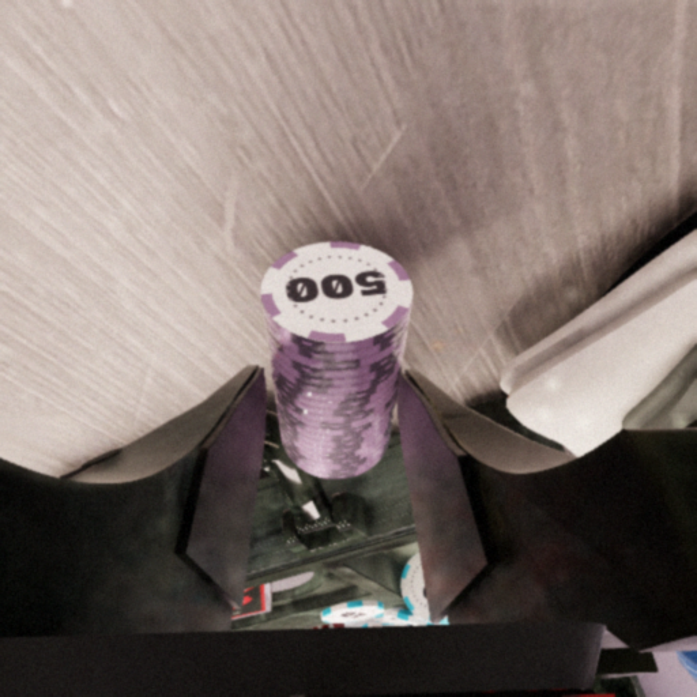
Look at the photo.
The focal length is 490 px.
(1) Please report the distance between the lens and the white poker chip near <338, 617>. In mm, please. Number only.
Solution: 300
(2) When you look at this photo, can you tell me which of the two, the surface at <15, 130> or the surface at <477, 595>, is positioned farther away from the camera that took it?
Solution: surface at <15, 130>
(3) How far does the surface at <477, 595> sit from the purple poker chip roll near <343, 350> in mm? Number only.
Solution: 57
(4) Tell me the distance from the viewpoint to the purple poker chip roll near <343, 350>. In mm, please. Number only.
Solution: 114
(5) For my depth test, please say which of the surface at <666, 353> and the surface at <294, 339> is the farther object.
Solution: surface at <666, 353>
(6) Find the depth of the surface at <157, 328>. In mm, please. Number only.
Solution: 174
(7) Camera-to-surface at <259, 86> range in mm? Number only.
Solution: 118
